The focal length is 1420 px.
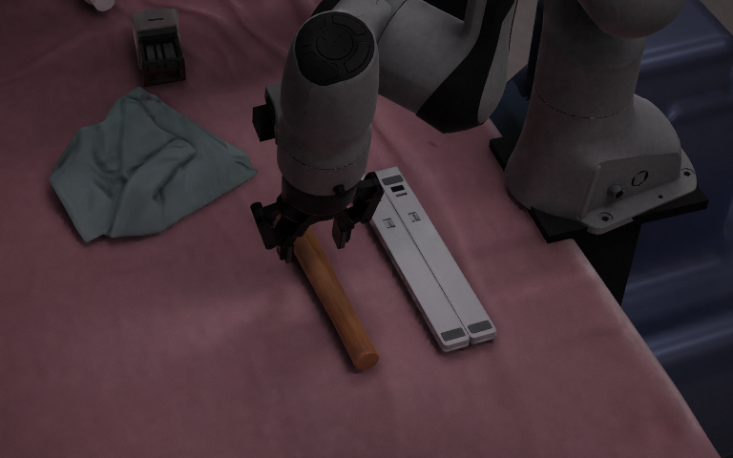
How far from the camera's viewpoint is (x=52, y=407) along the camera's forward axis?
139.6cm

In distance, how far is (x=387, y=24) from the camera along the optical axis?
1.282m

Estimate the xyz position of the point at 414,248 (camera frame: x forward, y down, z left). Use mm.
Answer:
(1551, 21, -53)

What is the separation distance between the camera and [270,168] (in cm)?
165.7

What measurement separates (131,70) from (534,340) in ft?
2.088

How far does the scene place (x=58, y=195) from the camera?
62.45 inches

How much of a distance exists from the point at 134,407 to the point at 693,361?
86.7 cm

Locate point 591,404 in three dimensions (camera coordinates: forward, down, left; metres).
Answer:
(1.429, 0.177, -0.227)

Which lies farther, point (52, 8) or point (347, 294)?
point (52, 8)

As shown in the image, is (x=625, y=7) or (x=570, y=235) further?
(x=570, y=235)

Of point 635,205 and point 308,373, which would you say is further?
point 635,205

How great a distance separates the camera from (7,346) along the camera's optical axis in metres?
1.449

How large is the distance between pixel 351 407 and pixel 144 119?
45.5 cm

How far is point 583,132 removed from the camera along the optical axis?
153.3 cm

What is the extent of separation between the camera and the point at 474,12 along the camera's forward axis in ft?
4.080

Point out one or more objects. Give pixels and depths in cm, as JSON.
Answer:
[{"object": "wooden rolling pin", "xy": [322, 273], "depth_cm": 150.4}, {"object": "cloth", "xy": [107, 166], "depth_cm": 160.6}, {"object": "long flat white slab", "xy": [442, 282], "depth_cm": 151.6}]

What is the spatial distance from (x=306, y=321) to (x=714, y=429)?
2.719 ft

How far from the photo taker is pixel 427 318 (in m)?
1.483
